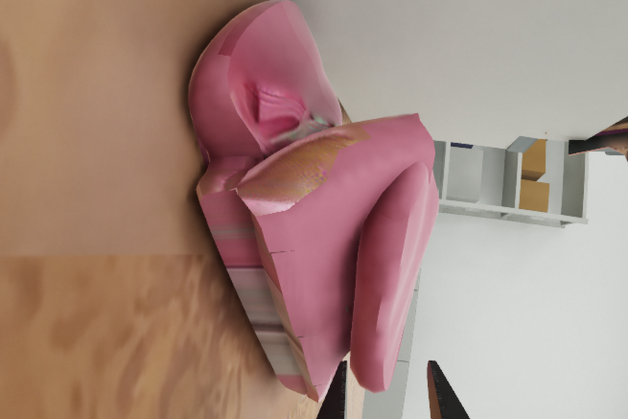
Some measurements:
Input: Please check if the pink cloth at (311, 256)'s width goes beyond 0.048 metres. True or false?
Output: true
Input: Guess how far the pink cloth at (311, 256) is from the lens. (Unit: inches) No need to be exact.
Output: 5 inches
